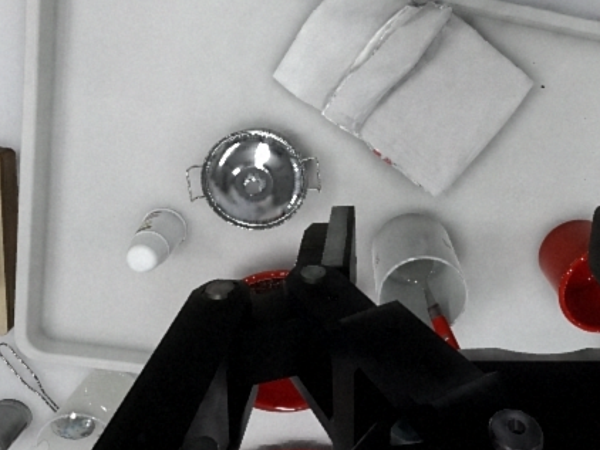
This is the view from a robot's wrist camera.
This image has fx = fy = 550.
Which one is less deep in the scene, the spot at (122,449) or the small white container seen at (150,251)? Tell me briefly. The spot at (122,449), it seems.
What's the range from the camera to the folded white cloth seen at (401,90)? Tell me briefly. The depth is 49.3 cm.
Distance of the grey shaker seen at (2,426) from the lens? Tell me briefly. Around 66.6 cm.
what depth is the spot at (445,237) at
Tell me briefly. 53.4 cm or so.
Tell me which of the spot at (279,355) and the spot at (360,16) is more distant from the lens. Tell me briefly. The spot at (360,16) is further.
